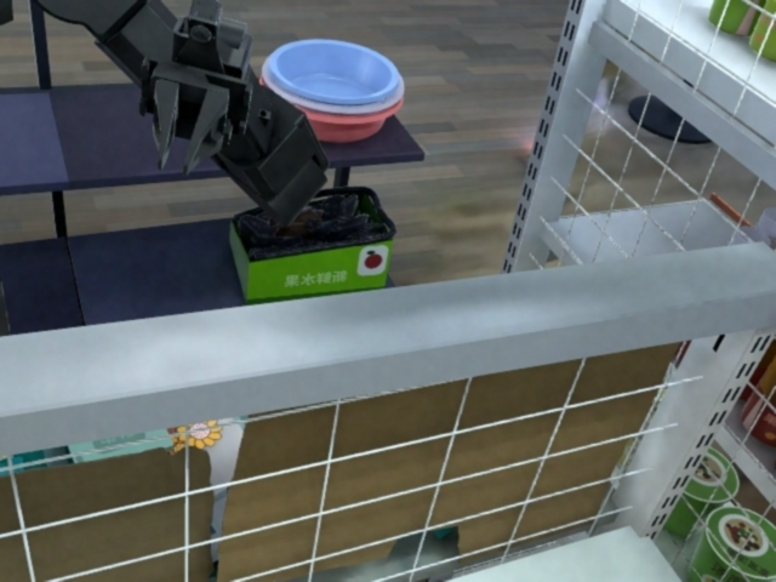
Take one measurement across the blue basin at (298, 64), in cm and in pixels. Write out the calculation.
True span ≈ 34.4 cm
Edges: (268, 63), (399, 81)
Span in the image = √((399 − 268)² + (81 − 63)²) = 132 px
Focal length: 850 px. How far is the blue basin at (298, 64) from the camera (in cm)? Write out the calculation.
Depth = focal length × true span ÷ span in the image = 850 × 34.4 ÷ 132 = 221.5 cm
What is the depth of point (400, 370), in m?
0.576
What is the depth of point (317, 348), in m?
0.551
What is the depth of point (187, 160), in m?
0.752
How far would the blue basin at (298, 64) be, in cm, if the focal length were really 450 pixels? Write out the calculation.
Depth = focal length × true span ÷ span in the image = 450 × 34.4 ÷ 132 = 117.3 cm
